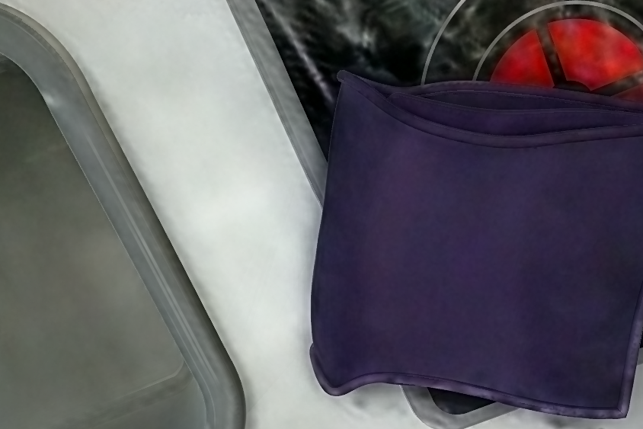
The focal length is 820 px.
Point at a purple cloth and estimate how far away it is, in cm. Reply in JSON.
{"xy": [491, 194], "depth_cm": 23.7}
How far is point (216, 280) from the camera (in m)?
0.262
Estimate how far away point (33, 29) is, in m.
0.234
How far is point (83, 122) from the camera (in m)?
0.241
